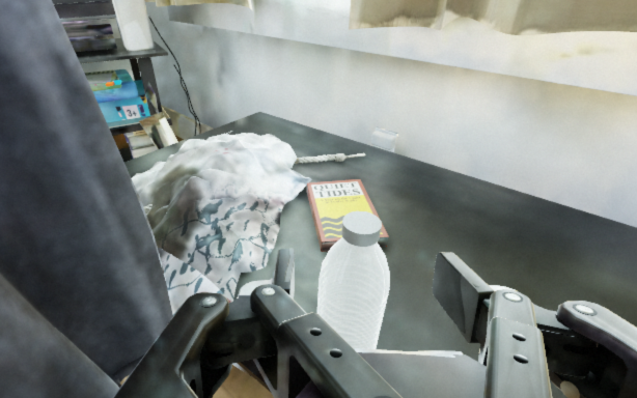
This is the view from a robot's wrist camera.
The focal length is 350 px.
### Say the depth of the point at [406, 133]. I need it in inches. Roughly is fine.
41 inches

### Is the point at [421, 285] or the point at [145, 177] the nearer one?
the point at [421, 285]

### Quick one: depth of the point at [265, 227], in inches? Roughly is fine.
22 inches

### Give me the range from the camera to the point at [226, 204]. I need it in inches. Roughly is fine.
22 inches

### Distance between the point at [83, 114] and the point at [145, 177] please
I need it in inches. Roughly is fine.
23 inches

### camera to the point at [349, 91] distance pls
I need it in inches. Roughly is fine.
44 inches

